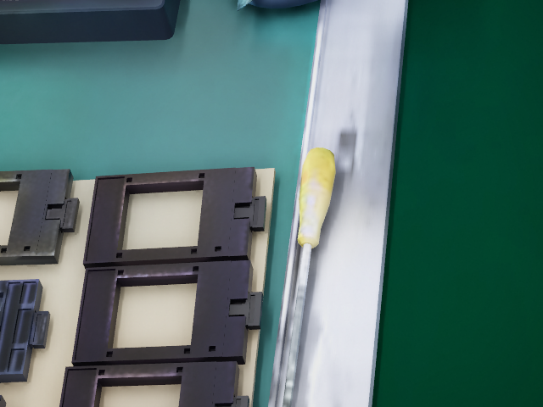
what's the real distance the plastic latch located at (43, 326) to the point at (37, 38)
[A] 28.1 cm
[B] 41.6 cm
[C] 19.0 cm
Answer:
[C] 19.0 cm
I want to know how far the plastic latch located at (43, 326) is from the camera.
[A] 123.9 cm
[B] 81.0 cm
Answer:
[B] 81.0 cm
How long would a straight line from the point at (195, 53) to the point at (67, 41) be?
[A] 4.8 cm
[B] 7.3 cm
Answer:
[B] 7.3 cm
